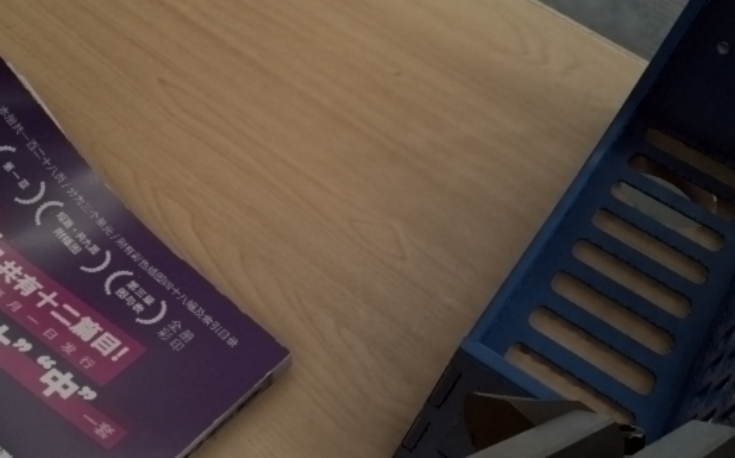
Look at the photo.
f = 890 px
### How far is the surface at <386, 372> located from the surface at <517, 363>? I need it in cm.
5.8

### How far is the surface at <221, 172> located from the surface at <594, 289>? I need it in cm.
17.8

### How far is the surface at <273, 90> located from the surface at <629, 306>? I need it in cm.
20.0

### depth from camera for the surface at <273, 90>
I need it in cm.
45.6

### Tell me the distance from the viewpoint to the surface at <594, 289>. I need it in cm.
41.5

